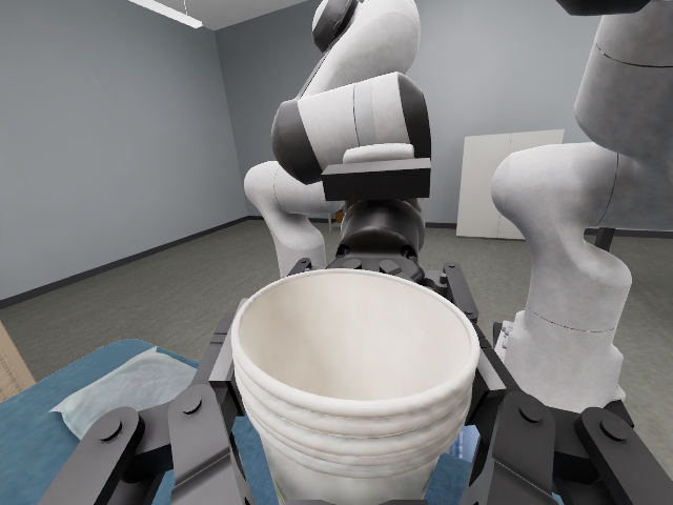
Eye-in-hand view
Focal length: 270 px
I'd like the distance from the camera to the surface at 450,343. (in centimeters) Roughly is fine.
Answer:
Around 9 centimeters.
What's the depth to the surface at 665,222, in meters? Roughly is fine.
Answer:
About 0.32 meters.
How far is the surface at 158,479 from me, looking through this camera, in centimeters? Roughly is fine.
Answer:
Roughly 8 centimeters.
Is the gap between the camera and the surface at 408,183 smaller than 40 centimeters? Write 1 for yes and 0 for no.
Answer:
1
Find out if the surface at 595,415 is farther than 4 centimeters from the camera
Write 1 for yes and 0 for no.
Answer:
1
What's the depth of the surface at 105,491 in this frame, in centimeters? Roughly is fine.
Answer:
I'd say 6 centimeters.
